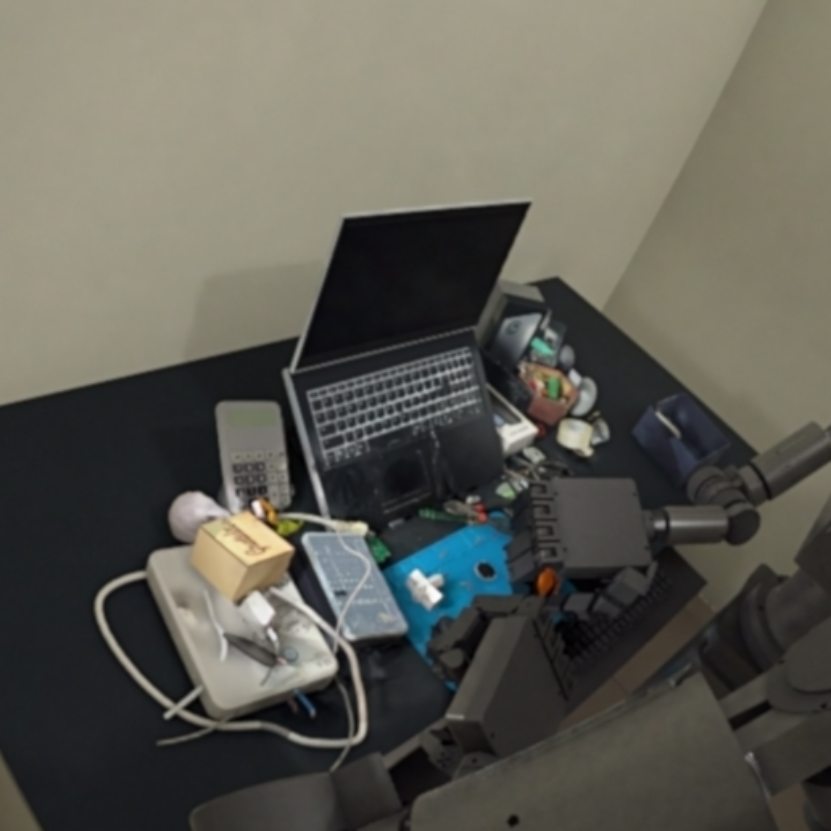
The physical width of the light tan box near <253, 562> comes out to 0.104 m.
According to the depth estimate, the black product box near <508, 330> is 1.436 m from the camera.
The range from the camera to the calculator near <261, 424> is 1.038 m.
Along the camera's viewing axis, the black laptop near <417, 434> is 1.180 m out.
